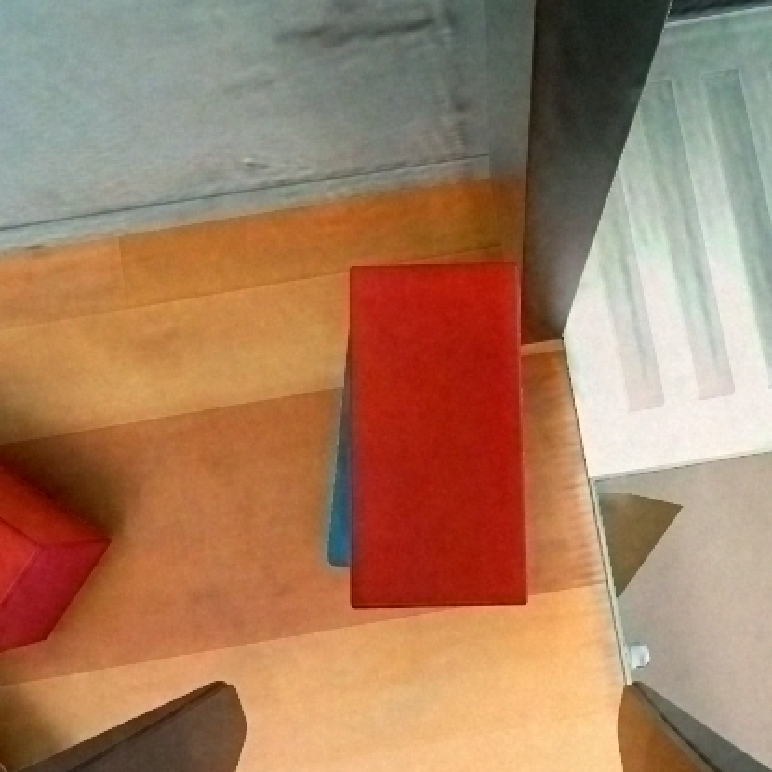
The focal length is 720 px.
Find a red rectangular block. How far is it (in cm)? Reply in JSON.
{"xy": [432, 451], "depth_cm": 12.2}
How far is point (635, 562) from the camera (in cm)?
26.8
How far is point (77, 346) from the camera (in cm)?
18.5
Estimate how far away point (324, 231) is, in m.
0.187
